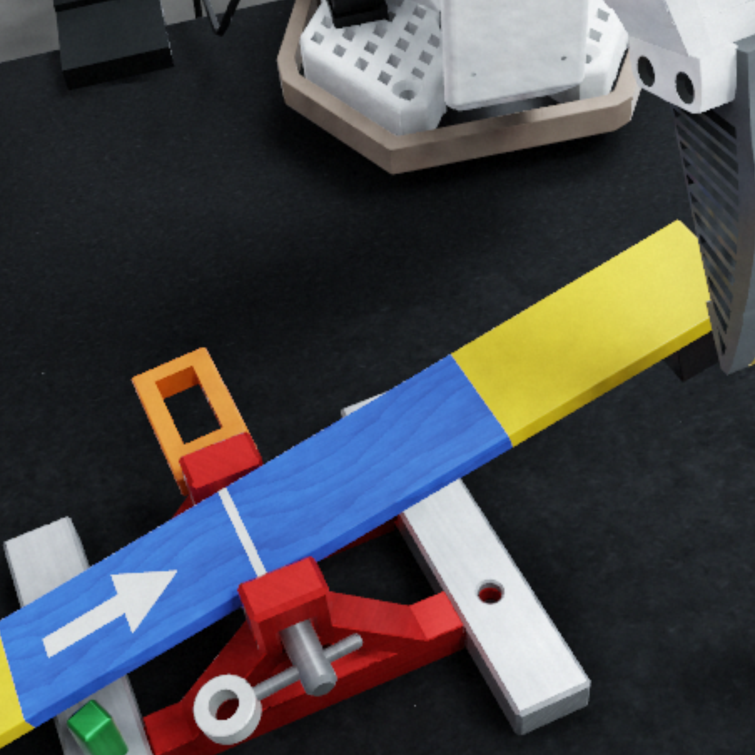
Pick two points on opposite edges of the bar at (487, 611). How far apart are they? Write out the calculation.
Real span ≈ 1.7 cm
Edges: (464, 625), (529, 588)
Apparent span = √((529 − 464)² + (625 − 588)²) = 75 px
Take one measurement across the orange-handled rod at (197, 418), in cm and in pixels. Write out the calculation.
Real span ≈ 2.0 cm
Edges: (157, 437), (233, 403)
Apparent span = √((233 − 157)² + (437 − 403)²) = 83 px
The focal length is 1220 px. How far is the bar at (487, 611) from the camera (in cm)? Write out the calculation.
Depth = focal length × real span / apparent span = 1220 × 1.7 / 75 = 27.7 cm
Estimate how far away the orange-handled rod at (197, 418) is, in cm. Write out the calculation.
Depth = focal length × real span / apparent span = 1220 × 2.0 / 83 = 29.4 cm
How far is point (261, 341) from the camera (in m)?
0.355
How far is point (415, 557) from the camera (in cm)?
29.8
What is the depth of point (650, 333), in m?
0.250
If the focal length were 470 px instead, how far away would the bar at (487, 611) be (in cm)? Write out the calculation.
Depth = focal length × real span / apparent span = 470 × 1.7 / 75 = 10.7 cm
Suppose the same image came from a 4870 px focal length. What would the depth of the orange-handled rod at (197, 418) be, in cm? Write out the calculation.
Depth = focal length × real span / apparent span = 4870 × 2.0 / 83 = 117.3 cm
